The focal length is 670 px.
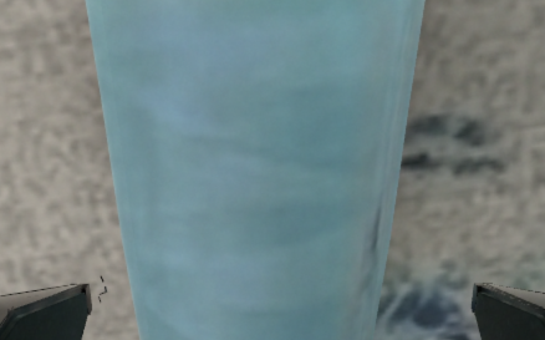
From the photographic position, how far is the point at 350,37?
0.08m

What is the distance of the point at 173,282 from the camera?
0.317 ft

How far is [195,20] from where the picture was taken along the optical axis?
0.08 meters

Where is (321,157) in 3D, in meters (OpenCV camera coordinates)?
(0.006, -0.002, 0.087)

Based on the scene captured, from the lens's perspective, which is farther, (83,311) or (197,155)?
(83,311)

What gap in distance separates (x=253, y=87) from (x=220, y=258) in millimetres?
25

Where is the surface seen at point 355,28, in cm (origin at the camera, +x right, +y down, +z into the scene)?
(1.0, -1.7, 8.2)

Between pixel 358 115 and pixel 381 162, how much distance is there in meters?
0.01

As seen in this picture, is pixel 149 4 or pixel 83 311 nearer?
pixel 149 4

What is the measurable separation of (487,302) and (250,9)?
0.215 feet

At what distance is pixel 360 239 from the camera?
9.7 cm

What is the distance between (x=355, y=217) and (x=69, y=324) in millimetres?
51

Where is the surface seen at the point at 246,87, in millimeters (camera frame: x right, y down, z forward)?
(-3, -10, 82)

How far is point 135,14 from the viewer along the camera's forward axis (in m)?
0.08

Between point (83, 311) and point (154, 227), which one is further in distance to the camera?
point (83, 311)

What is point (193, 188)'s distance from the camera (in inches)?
3.50

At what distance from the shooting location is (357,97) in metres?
0.09

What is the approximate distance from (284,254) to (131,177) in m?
0.02

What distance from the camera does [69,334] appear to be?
4.32 inches

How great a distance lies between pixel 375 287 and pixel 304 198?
0.03 metres

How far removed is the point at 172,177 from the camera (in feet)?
0.29
